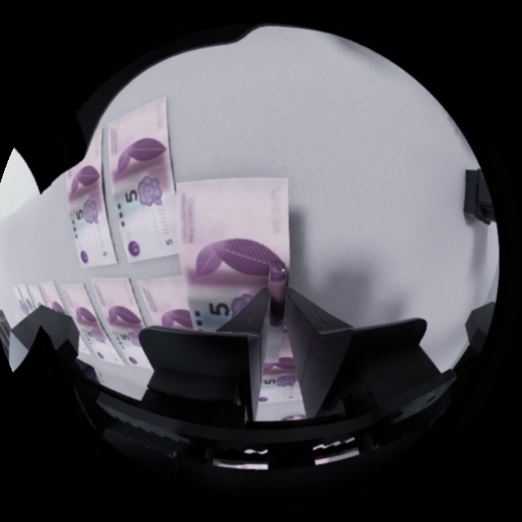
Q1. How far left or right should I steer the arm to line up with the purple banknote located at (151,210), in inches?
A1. left by 3.8

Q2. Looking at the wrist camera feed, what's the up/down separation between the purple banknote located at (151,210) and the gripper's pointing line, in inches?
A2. up by 2.0

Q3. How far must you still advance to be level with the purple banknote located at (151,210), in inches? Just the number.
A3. 1.4

